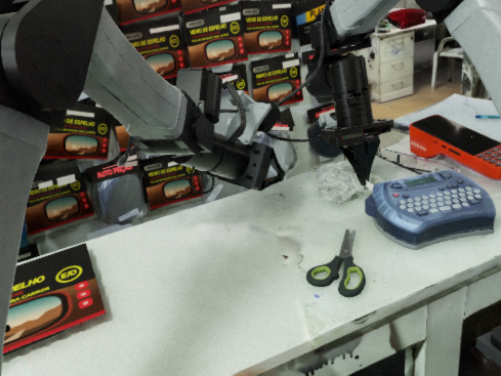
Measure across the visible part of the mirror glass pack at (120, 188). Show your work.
Actual size ~ 18.1 cm
Edge pixels: (93, 195), (142, 184)
Size in pixels = sqrt((142 - 93)**2 + (195 - 184)**2) = 50 px
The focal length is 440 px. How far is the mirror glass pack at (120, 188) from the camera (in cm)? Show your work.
Depth = focal length * actual size / size in pixels = 440 * 18.1 / 50 = 159.3 cm
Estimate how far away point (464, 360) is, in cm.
69.0
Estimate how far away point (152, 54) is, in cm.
151.5
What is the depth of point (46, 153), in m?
1.48
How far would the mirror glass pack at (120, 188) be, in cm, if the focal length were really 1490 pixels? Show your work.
Depth = focal length * actual size / size in pixels = 1490 * 18.1 / 50 = 539.4 cm
